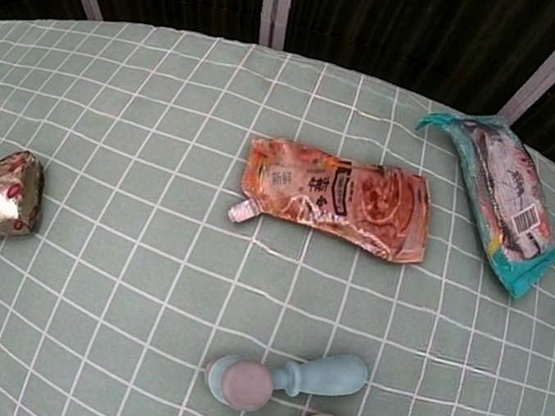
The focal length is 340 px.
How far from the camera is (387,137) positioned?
36.1 centimetres

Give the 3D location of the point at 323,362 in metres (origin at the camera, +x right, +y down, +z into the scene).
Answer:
(0.035, 0.115, 0.234)

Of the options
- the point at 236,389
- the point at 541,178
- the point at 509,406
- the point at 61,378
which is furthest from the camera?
the point at 541,178

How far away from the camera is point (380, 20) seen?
484mm

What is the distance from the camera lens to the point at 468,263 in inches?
12.29

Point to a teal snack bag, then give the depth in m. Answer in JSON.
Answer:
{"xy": [489, 162], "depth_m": 0.328}

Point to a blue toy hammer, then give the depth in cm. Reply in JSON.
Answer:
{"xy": [256, 381], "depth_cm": 18.5}

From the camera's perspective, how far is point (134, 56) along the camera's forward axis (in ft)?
1.24

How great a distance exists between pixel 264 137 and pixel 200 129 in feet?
0.22

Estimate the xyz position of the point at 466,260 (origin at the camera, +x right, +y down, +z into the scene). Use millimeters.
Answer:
(197, 52, 313)

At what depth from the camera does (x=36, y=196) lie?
277 mm

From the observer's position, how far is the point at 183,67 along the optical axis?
373 millimetres

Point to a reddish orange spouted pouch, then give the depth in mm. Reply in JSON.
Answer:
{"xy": [326, 200], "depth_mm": 301}

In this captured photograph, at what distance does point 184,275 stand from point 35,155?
0.739 ft

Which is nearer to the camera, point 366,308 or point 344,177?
point 366,308

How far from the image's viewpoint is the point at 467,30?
446 mm

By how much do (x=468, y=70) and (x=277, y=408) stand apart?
606mm

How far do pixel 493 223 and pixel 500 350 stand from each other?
133 mm

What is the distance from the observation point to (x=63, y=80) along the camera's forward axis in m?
0.35

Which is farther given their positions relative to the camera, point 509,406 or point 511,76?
point 511,76
